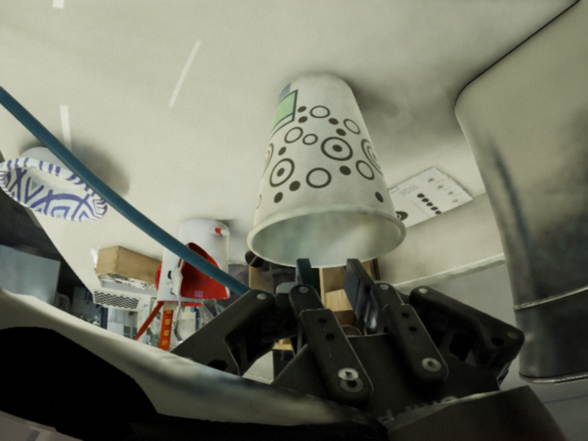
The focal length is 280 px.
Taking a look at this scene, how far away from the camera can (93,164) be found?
0.828 ft

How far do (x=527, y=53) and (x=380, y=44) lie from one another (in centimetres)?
11.1

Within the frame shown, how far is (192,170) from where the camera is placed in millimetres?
281

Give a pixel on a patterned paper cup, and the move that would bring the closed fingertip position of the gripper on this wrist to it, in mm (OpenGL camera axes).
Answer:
[305, 154], offset (-13, 65, 33)

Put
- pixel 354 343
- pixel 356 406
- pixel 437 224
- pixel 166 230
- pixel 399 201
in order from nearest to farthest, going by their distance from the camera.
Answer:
pixel 356 406
pixel 354 343
pixel 399 201
pixel 437 224
pixel 166 230

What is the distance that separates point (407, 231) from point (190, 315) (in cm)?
136.3

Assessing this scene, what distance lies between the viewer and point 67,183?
0.28m

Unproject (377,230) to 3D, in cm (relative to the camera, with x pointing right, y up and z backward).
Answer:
(5.4, -0.6, -17.5)

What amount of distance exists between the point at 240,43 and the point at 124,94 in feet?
0.33

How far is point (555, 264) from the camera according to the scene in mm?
105

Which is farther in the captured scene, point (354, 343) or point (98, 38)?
point (98, 38)

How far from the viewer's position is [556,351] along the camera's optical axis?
0.09 metres

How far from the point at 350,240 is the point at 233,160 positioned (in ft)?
0.48

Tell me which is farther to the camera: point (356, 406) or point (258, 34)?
point (258, 34)

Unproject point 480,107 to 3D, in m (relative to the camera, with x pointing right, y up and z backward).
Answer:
(0.136, 0.082, -0.161)

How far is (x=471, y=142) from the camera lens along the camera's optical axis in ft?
0.59

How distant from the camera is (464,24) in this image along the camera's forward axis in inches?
4.95

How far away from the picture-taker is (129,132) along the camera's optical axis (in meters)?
0.22

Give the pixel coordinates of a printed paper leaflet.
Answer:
(406, 198)
